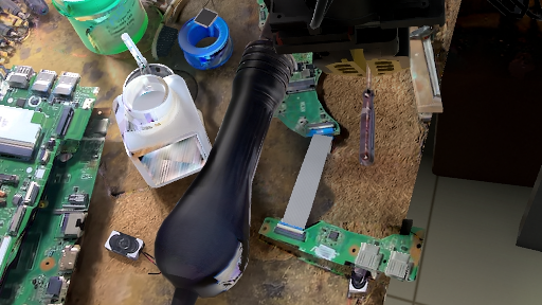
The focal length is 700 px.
### depth of the small electronic component located at 361,286
17.2 inches

### Any idea how far the spot at 472,57 is from the blue tape roll located at 186,41?
20.7 inches

### Using depth, how far is the spot at 197,281 from the small electronic component located at 361,286?
4.0 inches

### Estimate the camera's range to the screwdriver located at 368,160.
17.1 inches

### What's the camera's distance to the blue tape roll located at 186,41?
21.2 inches

### Between the screwdriver located at 368,160 and the small green daughter board located at 341,245, how far is it?
2.3 inches

